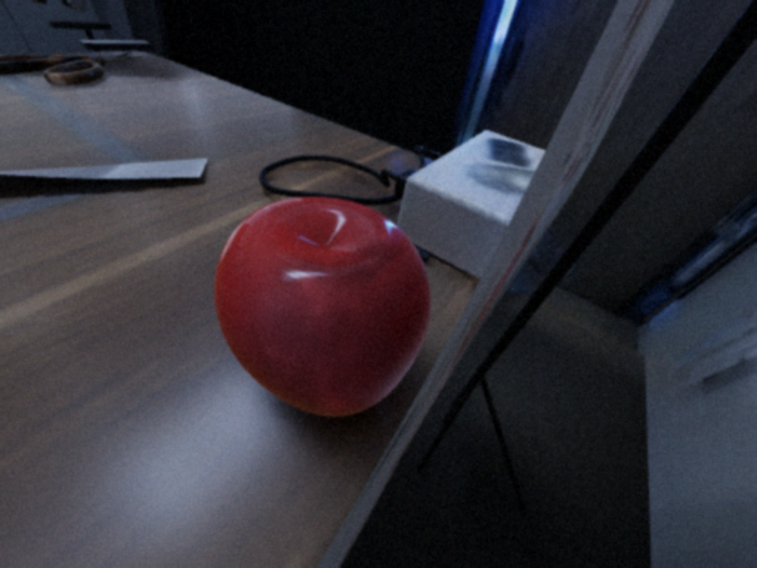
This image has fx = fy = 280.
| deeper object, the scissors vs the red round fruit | The scissors |
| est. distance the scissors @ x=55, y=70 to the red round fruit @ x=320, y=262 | 21 inches |
